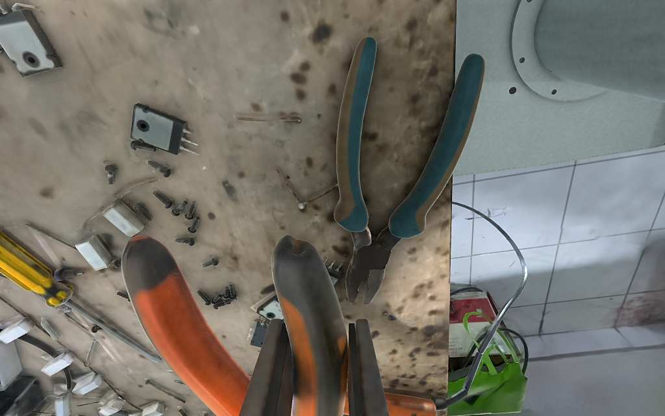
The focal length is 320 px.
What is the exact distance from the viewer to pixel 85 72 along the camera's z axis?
0.17 meters

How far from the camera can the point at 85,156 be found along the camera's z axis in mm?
194

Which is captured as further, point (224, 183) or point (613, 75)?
point (613, 75)

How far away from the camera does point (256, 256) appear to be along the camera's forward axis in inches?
9.14

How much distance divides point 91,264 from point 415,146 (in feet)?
0.76

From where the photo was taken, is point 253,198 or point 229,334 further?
point 229,334

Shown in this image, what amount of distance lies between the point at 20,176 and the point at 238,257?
0.466 ft

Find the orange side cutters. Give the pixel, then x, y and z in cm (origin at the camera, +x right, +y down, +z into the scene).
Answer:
(156,277), at (-5.3, 2.1, 9.8)

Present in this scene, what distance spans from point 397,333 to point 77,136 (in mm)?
264

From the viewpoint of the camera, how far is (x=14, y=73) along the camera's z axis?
0.17 meters

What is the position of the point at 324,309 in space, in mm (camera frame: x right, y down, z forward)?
(-2, 27, 87)

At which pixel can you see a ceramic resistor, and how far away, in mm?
(97, 249), 221 mm

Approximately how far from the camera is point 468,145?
0.63 m

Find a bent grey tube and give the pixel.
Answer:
(493, 327)

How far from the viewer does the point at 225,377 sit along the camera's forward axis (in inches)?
4.79

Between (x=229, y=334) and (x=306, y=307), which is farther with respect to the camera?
(x=229, y=334)

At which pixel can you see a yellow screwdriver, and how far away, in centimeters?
(15, 255), 22.1 centimeters

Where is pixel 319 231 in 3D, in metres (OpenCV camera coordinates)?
(-0.009, 0.016, 0.220)

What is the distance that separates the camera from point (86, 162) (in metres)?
0.20

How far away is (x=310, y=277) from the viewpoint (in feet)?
0.27

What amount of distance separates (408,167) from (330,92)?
6.4 centimetres
